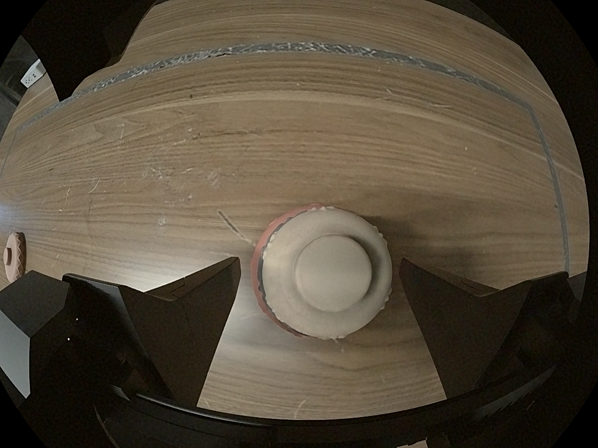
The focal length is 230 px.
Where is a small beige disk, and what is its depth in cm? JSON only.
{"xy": [334, 256], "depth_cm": 7.4}
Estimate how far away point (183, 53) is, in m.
0.207
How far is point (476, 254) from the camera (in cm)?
15.0
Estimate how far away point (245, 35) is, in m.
0.209
